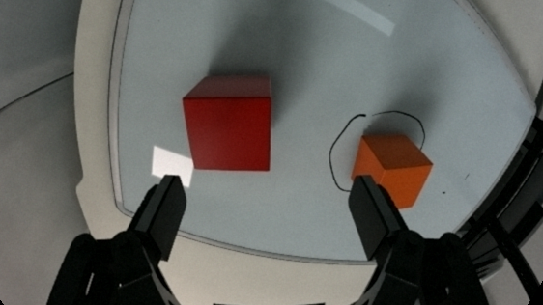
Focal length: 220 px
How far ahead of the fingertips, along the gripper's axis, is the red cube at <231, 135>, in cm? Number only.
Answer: 2.6
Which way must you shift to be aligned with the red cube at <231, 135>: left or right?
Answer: left
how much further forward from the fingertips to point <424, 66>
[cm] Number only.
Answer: 7.6
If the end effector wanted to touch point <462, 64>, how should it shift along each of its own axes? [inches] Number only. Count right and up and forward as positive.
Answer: +7.6, +2.5, +3.0
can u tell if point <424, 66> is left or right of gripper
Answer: right
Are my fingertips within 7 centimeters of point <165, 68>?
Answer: No.
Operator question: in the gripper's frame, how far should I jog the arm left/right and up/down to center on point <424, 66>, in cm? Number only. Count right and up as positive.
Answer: +13.9, +5.3
